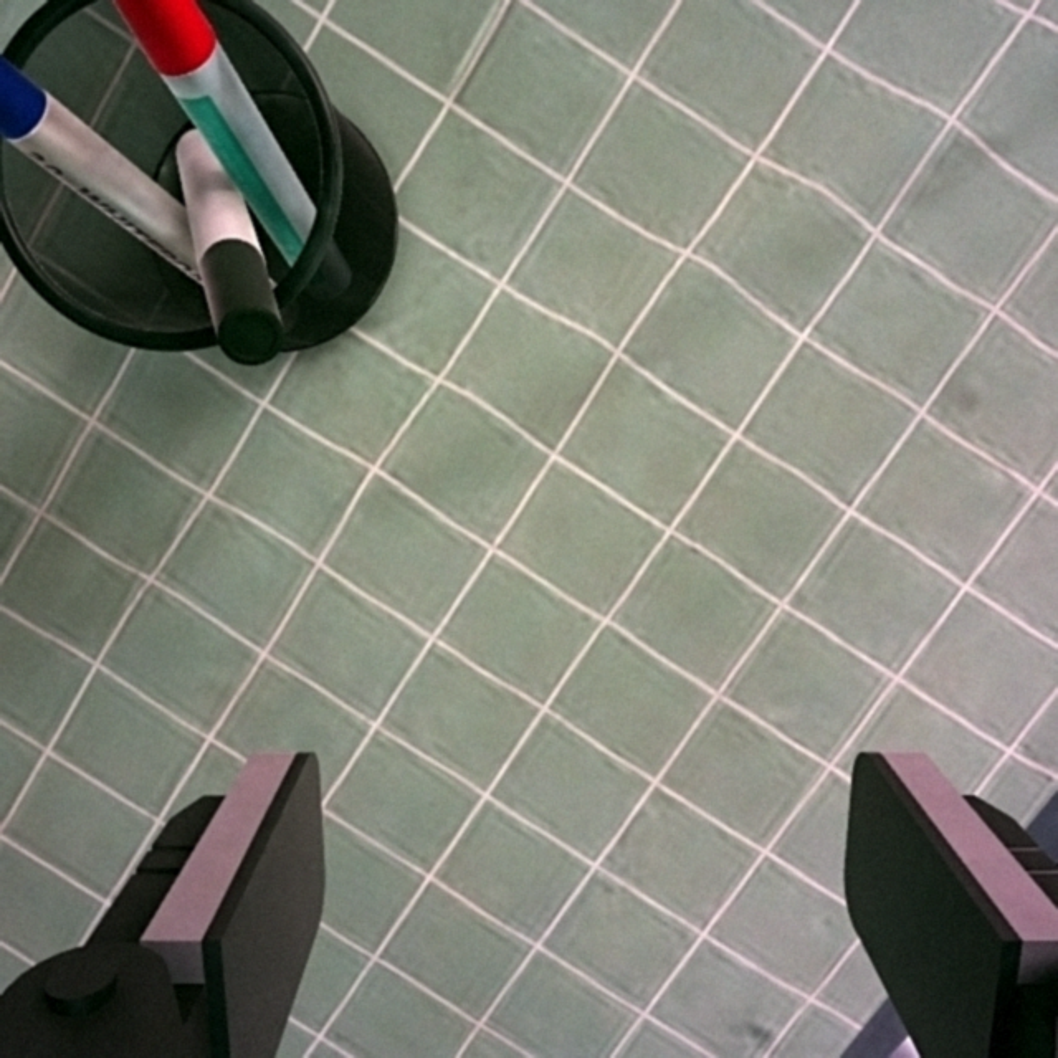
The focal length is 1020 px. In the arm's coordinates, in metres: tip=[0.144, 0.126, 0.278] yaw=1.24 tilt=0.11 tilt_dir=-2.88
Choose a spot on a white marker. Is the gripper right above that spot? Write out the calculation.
White marker: at (204, 202)
Spot straight below the gripper: (589, 526)
Offset right in the image ≈ -0.103 m
Offset up in the image ≈ 0.097 m
Image right, in the arm's axes = (cos(yaw), sin(yaw)) = (cos(1.24), sin(1.24)) = (0.325, 0.946)
Image up, in the arm's axes = (-sin(yaw), cos(yaw)) = (-0.946, 0.325)
Move = offset right × image right + offset up × image up = -0.103 × (0.325, 0.946) + 0.097 × (-0.946, 0.325) = (-0.125, -0.066) m
Goal = tip + move = (0.144, 0.126) + (-0.125, -0.066) = (0.019, 0.060) m
Length of the move = √((-0.125)² + (-0.066)²) = 0.141 m
Lined up (within 0.02 m)? 0.141 ≥ 0.02, so no
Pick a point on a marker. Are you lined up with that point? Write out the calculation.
Marker: at (245, 154)
Spot straight below the gripper: (589, 526)
Offset right in the image ≈ -0.093 m
Offset up in the image ≈ 0.110 m
Image right, in the arm's axes = (cos(yaw), sin(yaw)) = (cos(1.24), sin(1.24)) = (0.325, 0.946)
Image up, in the arm's axes = (-sin(yaw), cos(yaw)) = (-0.946, 0.325)
Move = offset right × image right + offset up × image up = -0.093 × (0.325, 0.946) + 0.110 × (-0.946, 0.325) = (-0.134, -0.052) m
Goal = tip + move = (0.144, 0.126) + (-0.134, -0.052) = (0.010, 0.074) m
Length of the move = √((-0.134)² + (-0.052)²) = 0.144 m
Lined up (within 0.02 m)? 0.144 ≥ 0.02, so no
